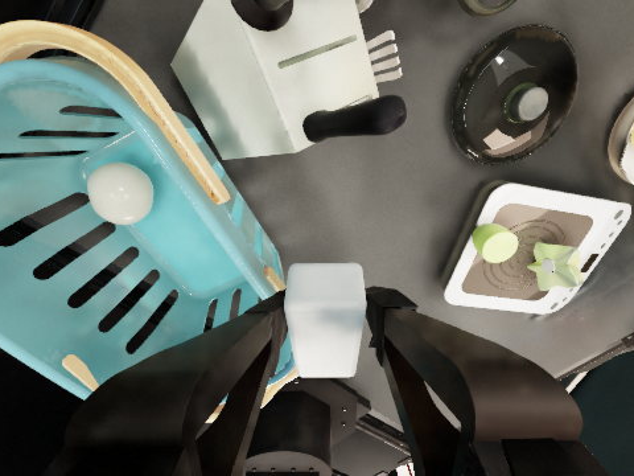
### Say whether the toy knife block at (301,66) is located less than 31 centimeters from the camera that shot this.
yes

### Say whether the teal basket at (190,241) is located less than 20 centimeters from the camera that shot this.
no

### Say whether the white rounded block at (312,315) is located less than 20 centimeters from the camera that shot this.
yes

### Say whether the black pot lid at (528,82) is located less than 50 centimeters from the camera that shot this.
yes

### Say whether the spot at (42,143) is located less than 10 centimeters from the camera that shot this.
no

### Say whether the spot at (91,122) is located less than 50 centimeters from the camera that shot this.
yes

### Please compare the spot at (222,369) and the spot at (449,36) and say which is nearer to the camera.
the spot at (222,369)

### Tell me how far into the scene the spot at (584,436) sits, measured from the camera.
77.6 centimeters

